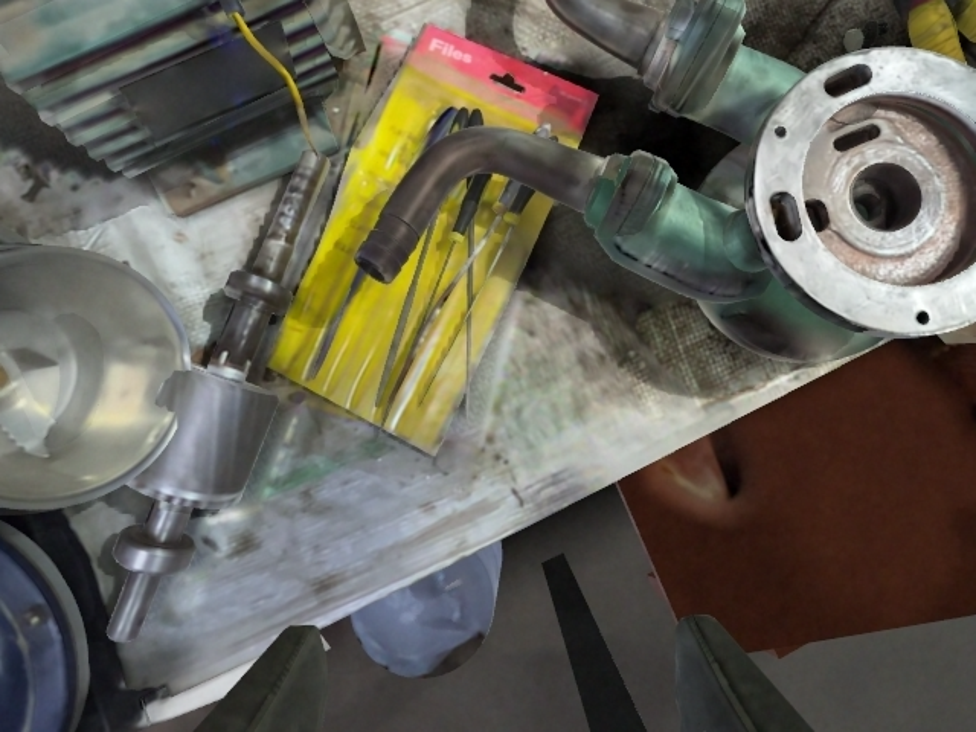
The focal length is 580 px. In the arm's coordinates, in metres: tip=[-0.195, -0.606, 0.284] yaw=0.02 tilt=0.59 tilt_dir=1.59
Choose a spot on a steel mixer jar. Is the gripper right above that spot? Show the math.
Steel mixer jar: at (28, 389)
Going straight down, the gripper lands at: (498, 485)
Error right in the picture ≈ -0.217 m
Error up in the picture ≈ 0.052 m
Picture right, in the arm's axes = (cos(yaw), sin(yaw)) = (cos(0.02), sin(0.02)) = (1.000, 0.020)
Picture up, in the arm's axes = (-sin(yaw), cos(yaw)) = (-0.020, 1.000)
Move = error right × picture right + error up × picture up = -0.217 × (1.000, 0.020) + 0.052 × (-0.020, 1.000) = (-0.218, 0.048) m
Target = tip + move = (-0.195, -0.606) + (-0.218, 0.048) = (-0.413, -0.558) m
Distance to move = √((-0.218)² + 0.048²) = 0.223 m
Lined up (within 0.02 m)? 0.223 ≥ 0.02, so no
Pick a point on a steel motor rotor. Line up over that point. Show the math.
Steel motor rotor: at (214, 458)
Going straight down, the gripper lands at: (498, 485)
Error right in the picture ≈ -0.131 m
Error up in the picture ≈ 0.020 m
Picture right, in the arm's axes = (cos(yaw), sin(yaw)) = (cos(0.02), sin(0.02)) = (1.000, 0.020)
Picture up, in the arm's axes = (-sin(yaw), cos(yaw)) = (-0.020, 1.000)
Move = error right × picture right + error up × picture up = -0.131 × (1.000, 0.020) + 0.020 × (-0.020, 1.000) = (-0.131, 0.017) m
Target = tip + move = (-0.195, -0.606) + (-0.131, 0.017) = (-0.326, -0.589) m
Distance to move = √((-0.131)² + 0.017²) = 0.132 m
Lined up before moving (within 0.02 m)? 0.132 ≥ 0.02, so no
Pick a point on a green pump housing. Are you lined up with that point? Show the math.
Green pump housing: at (857, 183)
Going straight down, the gripper lands at: (498, 485)
Error right in the picture ≈ 0.159 m
Error up in the picture ≈ 0.135 m
Picture right, in the arm's axes = (cos(yaw), sin(yaw)) = (cos(0.02), sin(0.02)) = (1.000, 0.020)
Picture up, in the arm's axes = (-sin(yaw), cos(yaw)) = (-0.020, 1.000)
Move = error right × picture right + error up × picture up = 0.159 × (1.000, 0.020) + 0.135 × (-0.020, 1.000) = (0.156, 0.138) m
Target = tip + move = (-0.195, -0.606) + (0.156, 0.138) = (-0.039, -0.468) m
Distance to move = √(0.156² + 0.138²) = 0.208 m
Lined up (within 0.02 m)? 0.208 ≥ 0.02, so no
